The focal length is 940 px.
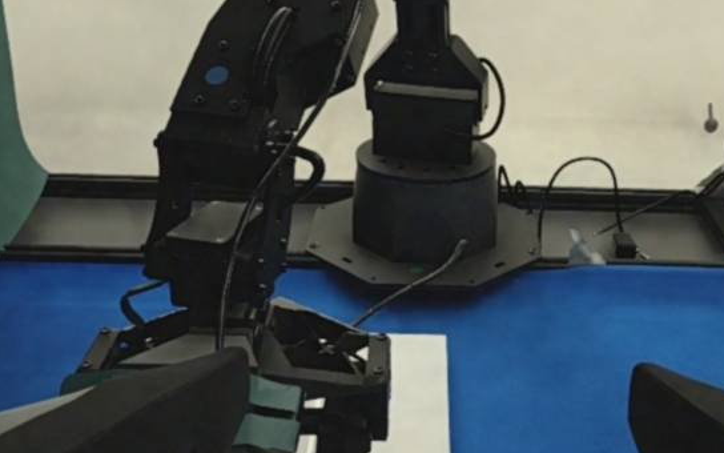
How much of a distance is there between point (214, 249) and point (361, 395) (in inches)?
4.52

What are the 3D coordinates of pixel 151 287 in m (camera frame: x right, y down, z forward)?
(-0.096, 0.028, 0.441)

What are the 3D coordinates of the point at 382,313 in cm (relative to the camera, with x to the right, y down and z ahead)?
(1.7, 7.0, 76.0)

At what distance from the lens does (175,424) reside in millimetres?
133

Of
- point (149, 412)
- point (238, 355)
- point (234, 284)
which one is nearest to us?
point (149, 412)

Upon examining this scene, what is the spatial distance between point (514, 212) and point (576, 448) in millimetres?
321

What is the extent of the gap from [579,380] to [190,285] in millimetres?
352

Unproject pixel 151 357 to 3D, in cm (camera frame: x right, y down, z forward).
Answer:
(-8.3, 5.2, 38.2)

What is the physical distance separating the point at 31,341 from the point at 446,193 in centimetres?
33.7

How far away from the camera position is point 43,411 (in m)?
0.120

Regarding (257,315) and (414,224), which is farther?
(414,224)

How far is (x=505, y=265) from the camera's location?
2.567 feet

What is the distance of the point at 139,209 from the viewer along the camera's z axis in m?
0.958

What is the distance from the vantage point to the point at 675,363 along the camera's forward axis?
2.263 ft

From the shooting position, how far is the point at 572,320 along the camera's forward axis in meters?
0.747

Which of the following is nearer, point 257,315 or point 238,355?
point 238,355

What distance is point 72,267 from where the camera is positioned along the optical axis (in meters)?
0.816

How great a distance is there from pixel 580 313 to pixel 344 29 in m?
0.408

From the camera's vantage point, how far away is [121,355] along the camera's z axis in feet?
1.521

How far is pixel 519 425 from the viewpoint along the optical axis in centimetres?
62.4

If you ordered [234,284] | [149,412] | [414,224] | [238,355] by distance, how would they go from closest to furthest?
[149,412] < [238,355] < [234,284] < [414,224]

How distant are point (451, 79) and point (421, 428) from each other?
0.296m

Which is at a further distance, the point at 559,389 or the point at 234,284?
the point at 559,389
